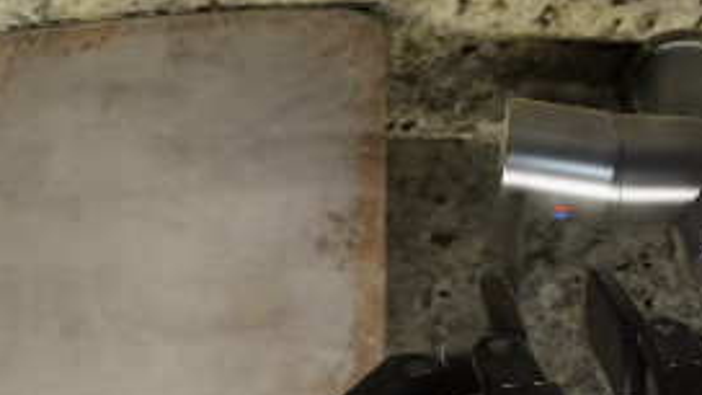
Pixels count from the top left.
Tell me whether the surface at (429,42) is above or below the gripper axis in the wrist view, and how far. In mm, please. Leave out the unit. Positive means down. Answer: -70
Q: in the gripper frame, how should the end effector translate to align with the surface at (83,135)? In mm, please. Leave out the unit. Count left and down as positive. Answer: (160, -44)
tcp to the surface at (264,212) along the approach axis, how far
In mm, please. Leave out the unit. Answer: 32
Compute the lateral displacement of the surface at (264,212) from the center of the fingertips. In mm, please. Leave out the unit. Positive means left. Answer: 86
